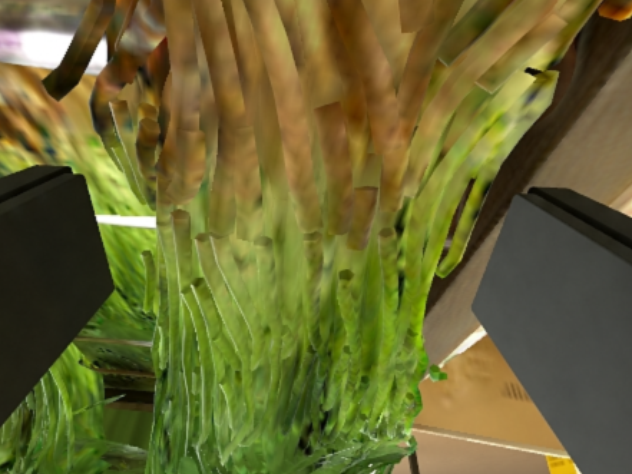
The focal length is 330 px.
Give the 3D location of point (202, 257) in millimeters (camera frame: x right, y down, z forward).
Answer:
(-23, 4, 64)

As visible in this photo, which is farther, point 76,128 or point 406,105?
point 76,128

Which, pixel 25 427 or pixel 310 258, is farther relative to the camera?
pixel 25 427

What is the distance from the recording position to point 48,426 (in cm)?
13.3

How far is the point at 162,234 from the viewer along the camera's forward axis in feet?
0.23

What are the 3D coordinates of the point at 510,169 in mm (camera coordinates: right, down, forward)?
(55, -19, 100)

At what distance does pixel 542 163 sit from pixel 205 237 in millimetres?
86

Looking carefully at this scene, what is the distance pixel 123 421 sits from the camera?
286 mm

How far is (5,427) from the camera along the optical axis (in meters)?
0.14

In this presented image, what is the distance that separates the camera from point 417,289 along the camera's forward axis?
81 mm

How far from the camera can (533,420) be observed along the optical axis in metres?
0.71

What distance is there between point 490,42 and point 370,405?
10.5 cm

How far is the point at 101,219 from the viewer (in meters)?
0.12

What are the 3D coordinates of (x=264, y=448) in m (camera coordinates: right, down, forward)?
(-0.018, 0.071, 0.108)

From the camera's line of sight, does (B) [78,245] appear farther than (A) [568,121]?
No

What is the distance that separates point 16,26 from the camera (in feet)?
0.23

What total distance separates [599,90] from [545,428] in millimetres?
851

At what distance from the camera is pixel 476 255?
4.57 inches

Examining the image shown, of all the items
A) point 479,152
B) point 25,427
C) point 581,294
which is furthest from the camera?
point 25,427

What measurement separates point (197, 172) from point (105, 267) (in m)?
0.03

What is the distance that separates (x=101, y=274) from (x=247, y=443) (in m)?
0.07

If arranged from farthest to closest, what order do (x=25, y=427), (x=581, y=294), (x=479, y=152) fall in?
(x=25, y=427) → (x=479, y=152) → (x=581, y=294)

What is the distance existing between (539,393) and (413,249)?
3.3 cm
